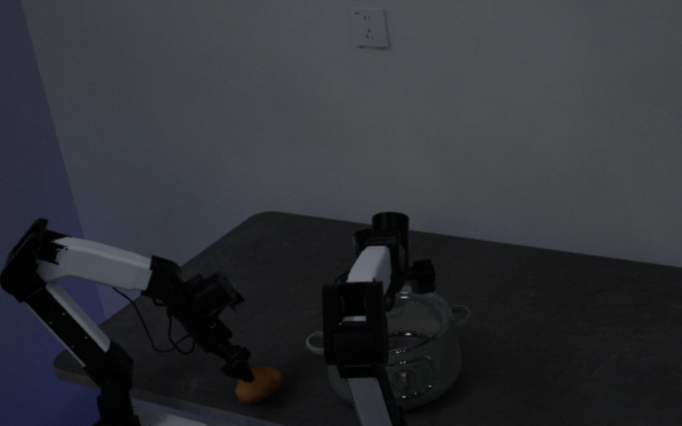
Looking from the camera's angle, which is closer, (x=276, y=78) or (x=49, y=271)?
(x=49, y=271)

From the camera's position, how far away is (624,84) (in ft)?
8.175

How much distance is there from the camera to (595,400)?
2.215 meters

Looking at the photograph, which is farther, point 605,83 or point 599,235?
point 599,235

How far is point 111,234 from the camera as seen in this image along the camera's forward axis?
3.555 meters

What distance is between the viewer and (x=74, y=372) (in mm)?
2585

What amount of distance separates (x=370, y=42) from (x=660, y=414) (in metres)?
1.070

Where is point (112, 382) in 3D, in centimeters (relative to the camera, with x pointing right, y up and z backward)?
(-41.1, -30.4, -226.6)

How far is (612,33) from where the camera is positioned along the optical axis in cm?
245.8

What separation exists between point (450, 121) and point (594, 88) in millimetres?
357

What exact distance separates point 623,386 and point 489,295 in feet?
1.451

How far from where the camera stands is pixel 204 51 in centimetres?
306.0

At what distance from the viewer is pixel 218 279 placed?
2.227 metres

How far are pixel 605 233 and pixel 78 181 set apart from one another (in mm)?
1563

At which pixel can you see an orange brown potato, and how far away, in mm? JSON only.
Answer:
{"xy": [251, 393], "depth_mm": 2349}

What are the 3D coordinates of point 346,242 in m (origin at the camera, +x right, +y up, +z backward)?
(0.014, -0.068, -2.941)

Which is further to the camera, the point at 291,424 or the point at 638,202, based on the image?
the point at 638,202

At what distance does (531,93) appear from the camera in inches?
103.03

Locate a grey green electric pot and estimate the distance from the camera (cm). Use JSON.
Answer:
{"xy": [432, 376], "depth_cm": 222.9}
